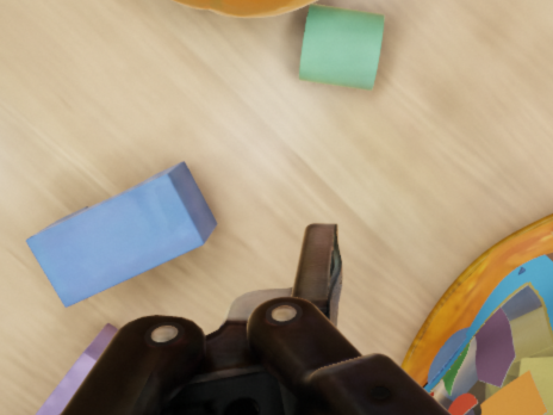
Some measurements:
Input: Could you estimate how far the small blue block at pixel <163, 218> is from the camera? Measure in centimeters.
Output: Roughly 32.9 cm
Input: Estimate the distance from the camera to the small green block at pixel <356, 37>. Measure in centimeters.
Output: Roughly 32.2 cm
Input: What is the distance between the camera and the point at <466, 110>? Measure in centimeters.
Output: Roughly 34.2 cm
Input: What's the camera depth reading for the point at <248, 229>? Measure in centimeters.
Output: Roughly 36.6 cm
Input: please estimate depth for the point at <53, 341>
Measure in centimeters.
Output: Roughly 39.0 cm
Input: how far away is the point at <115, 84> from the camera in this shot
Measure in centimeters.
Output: Roughly 35.5 cm
